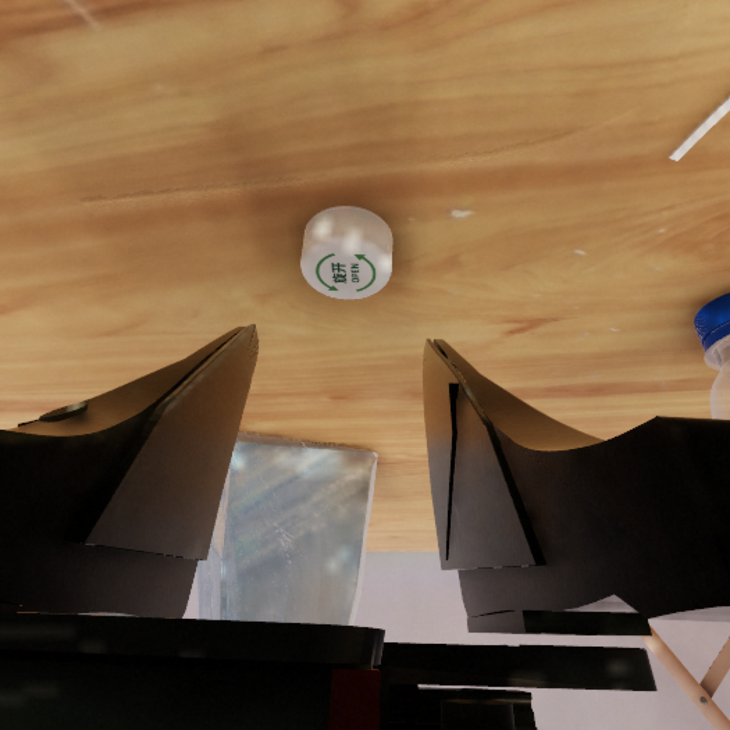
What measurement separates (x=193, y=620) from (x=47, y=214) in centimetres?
17.4

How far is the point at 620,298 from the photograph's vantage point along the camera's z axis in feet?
0.602

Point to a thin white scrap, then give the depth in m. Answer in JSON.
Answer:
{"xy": [677, 152], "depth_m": 0.126}

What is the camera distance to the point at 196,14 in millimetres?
104

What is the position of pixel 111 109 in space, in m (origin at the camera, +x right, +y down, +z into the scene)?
(-0.068, -0.069, 0.125)

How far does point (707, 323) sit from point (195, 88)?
194 mm

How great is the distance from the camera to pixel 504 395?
0.097m

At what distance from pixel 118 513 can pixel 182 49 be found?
10.5 cm

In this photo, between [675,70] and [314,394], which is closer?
[675,70]

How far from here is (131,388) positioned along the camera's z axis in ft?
0.302

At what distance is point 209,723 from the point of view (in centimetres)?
2.7

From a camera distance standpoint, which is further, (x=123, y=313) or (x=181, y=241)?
(x=123, y=313)

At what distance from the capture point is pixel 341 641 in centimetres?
2.8

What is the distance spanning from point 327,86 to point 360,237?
42mm

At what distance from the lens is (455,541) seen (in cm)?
10.7

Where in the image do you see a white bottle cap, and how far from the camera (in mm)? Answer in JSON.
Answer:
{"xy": [353, 238], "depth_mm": 142}

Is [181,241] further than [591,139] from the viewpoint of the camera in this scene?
Yes

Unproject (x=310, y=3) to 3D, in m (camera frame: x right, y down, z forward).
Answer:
(-0.012, -0.080, 0.101)

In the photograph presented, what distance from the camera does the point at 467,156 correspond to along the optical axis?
132 mm
